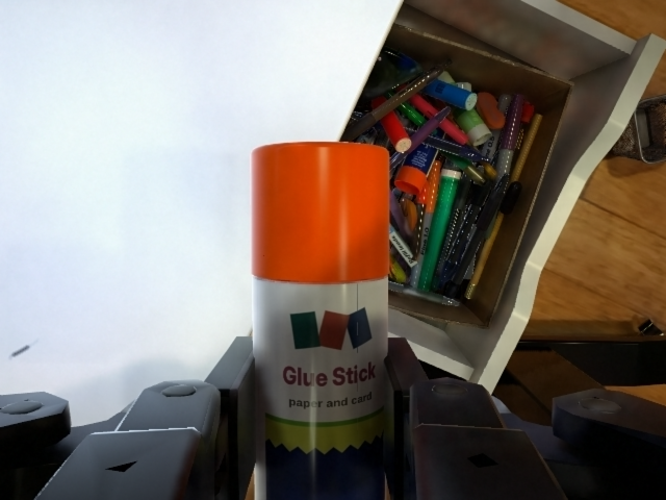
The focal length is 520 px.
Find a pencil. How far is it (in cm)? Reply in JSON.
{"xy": [472, 282], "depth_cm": 50.0}
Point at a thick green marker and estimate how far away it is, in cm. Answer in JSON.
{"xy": [433, 244], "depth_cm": 50.8}
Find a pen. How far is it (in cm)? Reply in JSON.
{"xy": [418, 294], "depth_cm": 48.5}
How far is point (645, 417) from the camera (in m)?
0.06
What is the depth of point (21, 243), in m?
0.16
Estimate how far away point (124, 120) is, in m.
0.16
